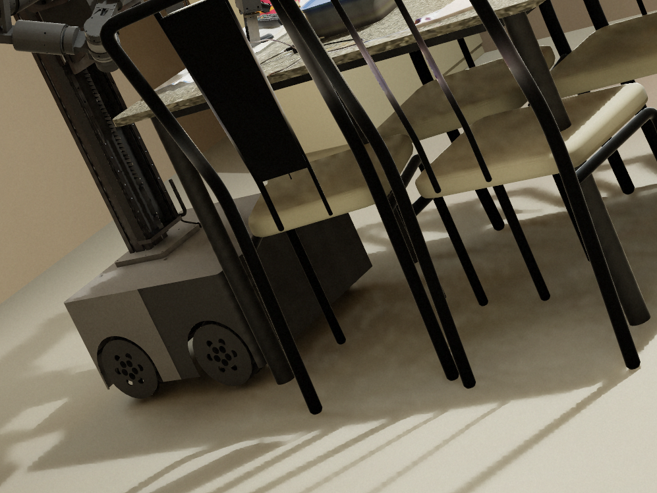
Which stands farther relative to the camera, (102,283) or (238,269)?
(102,283)

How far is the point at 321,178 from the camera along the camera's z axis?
4.713 metres

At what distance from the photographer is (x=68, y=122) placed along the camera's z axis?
17.358 ft

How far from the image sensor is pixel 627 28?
4791mm

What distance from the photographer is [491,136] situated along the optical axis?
442.4cm

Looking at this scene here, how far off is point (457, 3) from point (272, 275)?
107.0cm

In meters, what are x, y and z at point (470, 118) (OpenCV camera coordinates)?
(0.336, -0.302, 4.769)

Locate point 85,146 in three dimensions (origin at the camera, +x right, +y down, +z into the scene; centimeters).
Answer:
(-63.7, -26.2, 529.9)

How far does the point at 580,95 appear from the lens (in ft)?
14.531

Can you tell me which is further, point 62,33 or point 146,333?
point 146,333

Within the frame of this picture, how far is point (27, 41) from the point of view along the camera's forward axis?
4730 millimetres

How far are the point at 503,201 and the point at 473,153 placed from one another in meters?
0.325

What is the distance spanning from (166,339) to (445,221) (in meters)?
0.820

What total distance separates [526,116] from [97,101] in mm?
1311

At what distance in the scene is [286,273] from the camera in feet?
16.756

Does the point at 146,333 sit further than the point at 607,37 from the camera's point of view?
Yes

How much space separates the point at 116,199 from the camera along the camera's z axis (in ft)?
17.494

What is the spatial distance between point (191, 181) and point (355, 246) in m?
0.667

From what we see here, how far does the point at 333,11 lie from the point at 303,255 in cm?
70.7

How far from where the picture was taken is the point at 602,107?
4.265 m

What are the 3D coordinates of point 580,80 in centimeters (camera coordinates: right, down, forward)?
(57.7, -38.1, 460.7)
